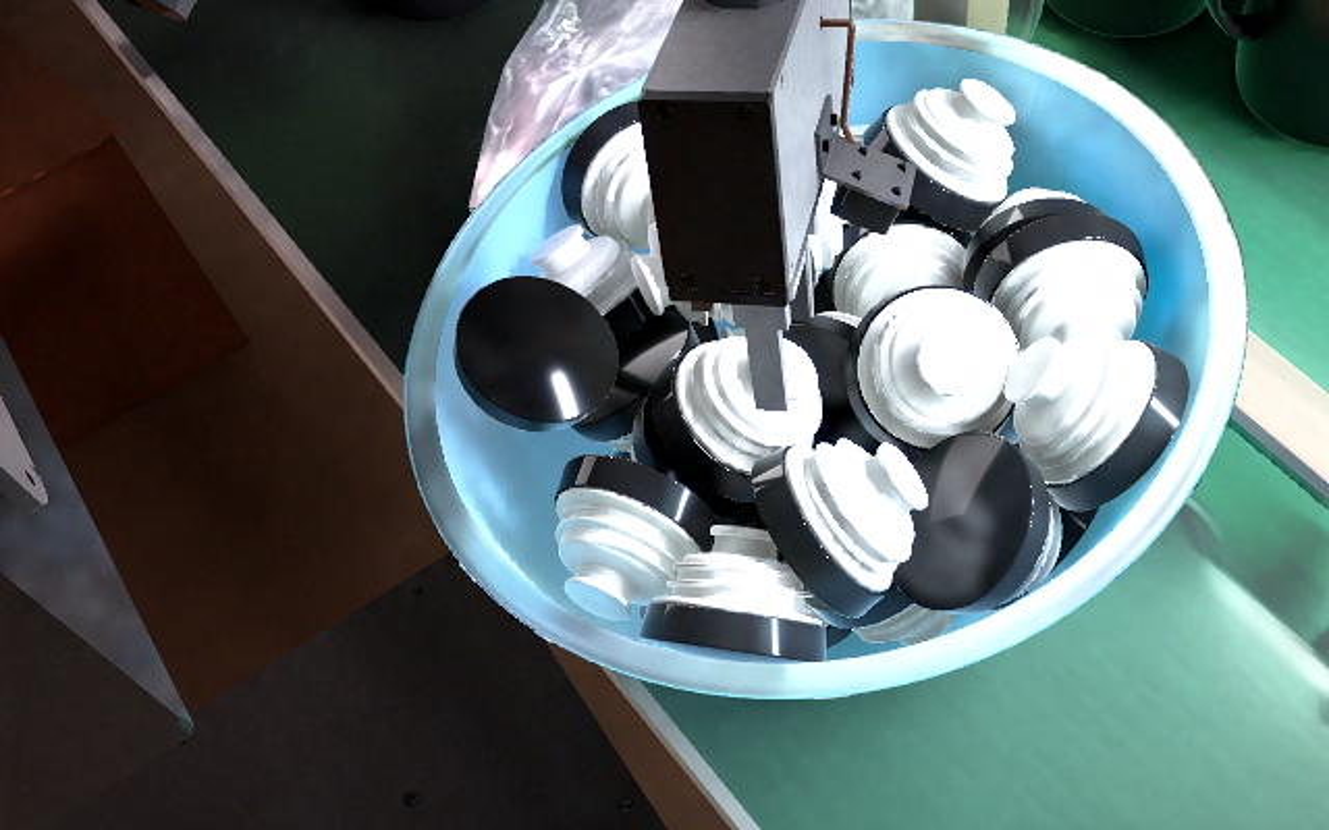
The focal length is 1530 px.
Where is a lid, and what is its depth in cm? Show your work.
Position in the image: (848, 538)
Endpoints: (781, 448), (897, 564)
Size in the image = sqrt((897 - 781)^2 + (564 - 448)^2) = 164 px
Actual size: about 6.8 cm
Depth = focal length * actual size / size in the image = 1530 * 6.8 / 164 = 63.4 cm
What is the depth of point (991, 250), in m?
0.700
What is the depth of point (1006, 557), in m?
0.607
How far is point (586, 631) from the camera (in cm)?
61.3
